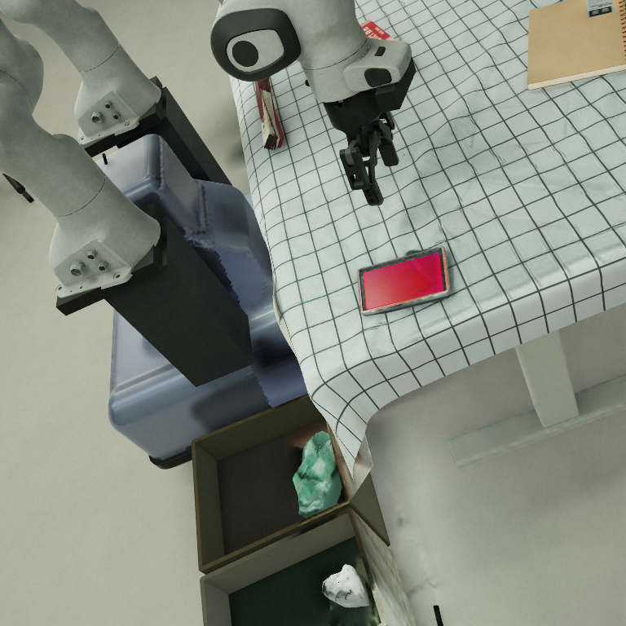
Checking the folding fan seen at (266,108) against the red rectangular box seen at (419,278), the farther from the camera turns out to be the folding fan.
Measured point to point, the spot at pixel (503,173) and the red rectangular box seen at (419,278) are 22.0 centimeters apart.
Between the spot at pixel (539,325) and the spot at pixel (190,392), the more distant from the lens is the spot at pixel (190,392).
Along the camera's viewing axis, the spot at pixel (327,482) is 136.7 centimeters out.
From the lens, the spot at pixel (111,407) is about 151.9 centimeters away.
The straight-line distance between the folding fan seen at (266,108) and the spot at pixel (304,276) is 45.3 centimeters.
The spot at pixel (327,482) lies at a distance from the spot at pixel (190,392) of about 36.8 centimeters.
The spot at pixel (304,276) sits 100.4 centimeters from the camera.
